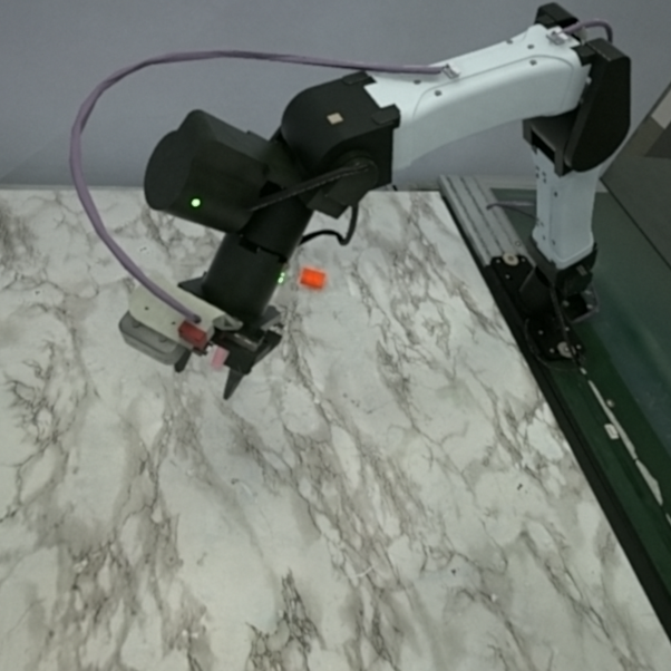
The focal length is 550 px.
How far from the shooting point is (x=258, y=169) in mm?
382

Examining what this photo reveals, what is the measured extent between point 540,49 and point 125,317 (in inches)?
14.60

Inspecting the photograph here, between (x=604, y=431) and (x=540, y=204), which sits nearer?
(x=540, y=204)

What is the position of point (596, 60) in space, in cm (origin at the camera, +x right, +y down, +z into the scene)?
(20.4, -21.5, 40.9)

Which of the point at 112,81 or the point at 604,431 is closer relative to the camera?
the point at 112,81

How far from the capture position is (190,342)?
368mm

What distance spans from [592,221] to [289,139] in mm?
794

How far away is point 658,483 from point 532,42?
55.7 cm

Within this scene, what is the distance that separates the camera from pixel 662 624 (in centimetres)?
58.6

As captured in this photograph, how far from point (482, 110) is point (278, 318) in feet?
0.795

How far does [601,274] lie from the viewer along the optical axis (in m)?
0.917

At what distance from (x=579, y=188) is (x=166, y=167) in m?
0.420

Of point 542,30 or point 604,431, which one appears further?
point 604,431

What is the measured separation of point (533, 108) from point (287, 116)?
0.204 m

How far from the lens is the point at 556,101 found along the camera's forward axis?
438 mm

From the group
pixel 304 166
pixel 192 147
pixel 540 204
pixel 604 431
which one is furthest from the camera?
pixel 604 431

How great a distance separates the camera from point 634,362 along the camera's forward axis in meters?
0.808

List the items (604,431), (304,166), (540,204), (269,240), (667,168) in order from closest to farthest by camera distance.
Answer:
1. (304,166)
2. (269,240)
3. (540,204)
4. (604,431)
5. (667,168)

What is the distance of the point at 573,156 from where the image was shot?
0.480 meters

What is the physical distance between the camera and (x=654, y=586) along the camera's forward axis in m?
0.609

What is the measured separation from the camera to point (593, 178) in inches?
22.08

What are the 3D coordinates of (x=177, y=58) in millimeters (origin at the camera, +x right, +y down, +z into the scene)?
(-116, -204, 401)

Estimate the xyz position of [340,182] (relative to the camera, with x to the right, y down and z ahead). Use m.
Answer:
(0.003, -0.108, 0.383)
